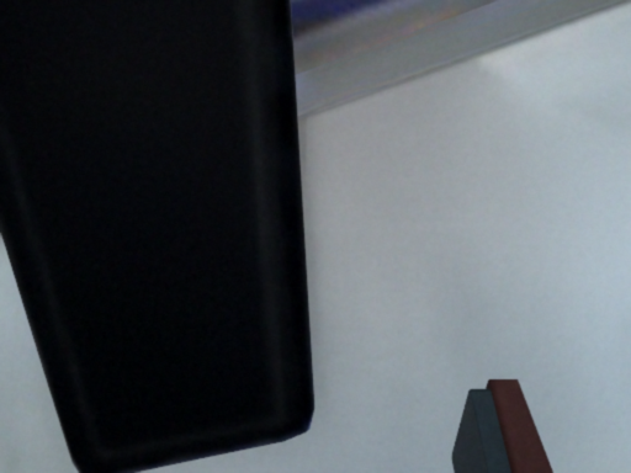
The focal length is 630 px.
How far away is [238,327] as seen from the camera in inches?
5.70

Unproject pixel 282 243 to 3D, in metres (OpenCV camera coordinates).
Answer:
(-0.007, 0.001, 0.136)

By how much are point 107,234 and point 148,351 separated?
31 millimetres

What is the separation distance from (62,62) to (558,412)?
0.479 ft

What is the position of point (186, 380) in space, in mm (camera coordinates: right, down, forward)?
(-31, 34, 151)

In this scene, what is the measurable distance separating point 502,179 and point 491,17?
0.046 m

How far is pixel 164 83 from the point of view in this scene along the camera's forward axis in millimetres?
122

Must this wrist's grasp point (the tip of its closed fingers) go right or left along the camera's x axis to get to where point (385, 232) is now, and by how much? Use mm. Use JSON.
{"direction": "right", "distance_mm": 32}

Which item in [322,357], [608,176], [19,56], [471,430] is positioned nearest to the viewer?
[471,430]

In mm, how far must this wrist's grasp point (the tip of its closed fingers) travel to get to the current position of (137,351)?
47

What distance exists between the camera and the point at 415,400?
0.167 m

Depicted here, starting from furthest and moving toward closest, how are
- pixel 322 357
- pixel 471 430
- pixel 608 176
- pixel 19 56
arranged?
pixel 322 357
pixel 608 176
pixel 19 56
pixel 471 430

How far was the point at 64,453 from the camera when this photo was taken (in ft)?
0.575

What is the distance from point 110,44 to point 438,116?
2.65 inches

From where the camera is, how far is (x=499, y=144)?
137mm

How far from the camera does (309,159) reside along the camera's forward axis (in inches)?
5.46

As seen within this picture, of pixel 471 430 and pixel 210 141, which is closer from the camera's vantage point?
pixel 471 430

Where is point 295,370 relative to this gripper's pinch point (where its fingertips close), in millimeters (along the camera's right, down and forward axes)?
(11, 11, 41)

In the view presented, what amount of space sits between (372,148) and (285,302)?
0.129 feet

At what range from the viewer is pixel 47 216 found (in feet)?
0.438

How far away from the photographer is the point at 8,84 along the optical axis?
0.122 m

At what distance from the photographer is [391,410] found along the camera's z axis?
0.552 ft

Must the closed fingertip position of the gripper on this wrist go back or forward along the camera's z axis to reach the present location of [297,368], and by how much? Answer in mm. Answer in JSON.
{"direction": "forward", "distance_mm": 41}

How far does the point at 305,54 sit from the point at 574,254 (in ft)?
0.315

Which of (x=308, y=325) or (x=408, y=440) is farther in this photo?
(x=408, y=440)

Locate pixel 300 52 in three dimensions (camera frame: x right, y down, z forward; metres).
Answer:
(-0.005, -0.055, 0.189)
